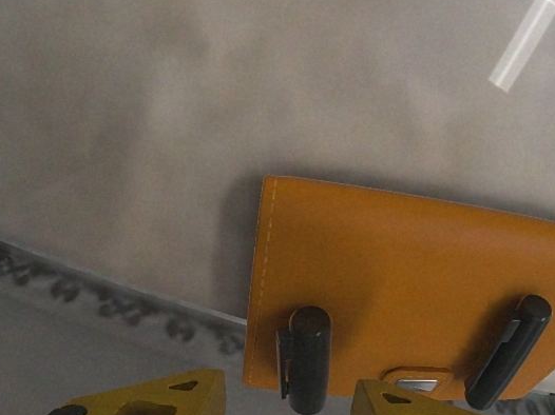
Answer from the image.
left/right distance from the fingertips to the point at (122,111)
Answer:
left by 3.8 cm
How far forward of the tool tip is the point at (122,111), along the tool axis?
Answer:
1.7 cm
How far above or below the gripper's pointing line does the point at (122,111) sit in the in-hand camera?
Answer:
up by 6.3 cm
